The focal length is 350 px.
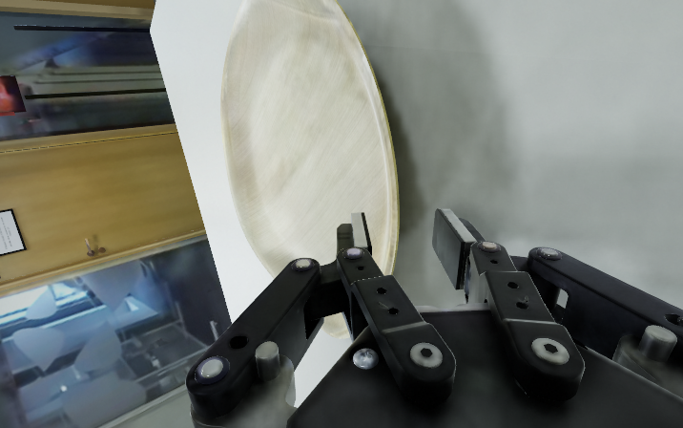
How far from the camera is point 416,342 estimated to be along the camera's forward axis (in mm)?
74

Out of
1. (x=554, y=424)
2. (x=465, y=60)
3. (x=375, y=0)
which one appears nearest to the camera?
(x=554, y=424)

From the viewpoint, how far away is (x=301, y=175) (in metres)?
0.292

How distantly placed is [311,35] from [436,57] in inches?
3.83

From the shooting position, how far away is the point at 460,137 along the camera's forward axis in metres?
0.168

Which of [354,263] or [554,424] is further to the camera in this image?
[354,263]

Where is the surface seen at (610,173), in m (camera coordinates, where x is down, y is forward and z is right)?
(-0.014, 0.124, 0.095)

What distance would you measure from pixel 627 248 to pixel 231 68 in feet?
0.997

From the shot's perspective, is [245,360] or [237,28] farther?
[237,28]

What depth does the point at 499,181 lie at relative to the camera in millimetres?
158

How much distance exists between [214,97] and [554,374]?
0.441 metres

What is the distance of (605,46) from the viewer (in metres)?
0.117

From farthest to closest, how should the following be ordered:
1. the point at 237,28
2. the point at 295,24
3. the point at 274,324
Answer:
1. the point at 237,28
2. the point at 295,24
3. the point at 274,324

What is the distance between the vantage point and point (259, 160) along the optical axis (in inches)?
13.61

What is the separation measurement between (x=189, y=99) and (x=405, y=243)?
0.433 metres

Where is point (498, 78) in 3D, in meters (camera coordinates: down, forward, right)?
(-0.057, 0.147, 0.066)

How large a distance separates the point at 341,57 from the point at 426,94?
0.205ft

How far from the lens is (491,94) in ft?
0.494

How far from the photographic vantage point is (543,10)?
12.8cm

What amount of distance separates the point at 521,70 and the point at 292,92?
0.175 meters

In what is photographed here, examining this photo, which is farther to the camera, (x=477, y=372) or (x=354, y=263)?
(x=354, y=263)

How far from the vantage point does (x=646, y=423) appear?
6.6 cm

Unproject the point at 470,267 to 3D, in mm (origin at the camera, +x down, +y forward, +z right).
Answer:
(19, 126, 47)
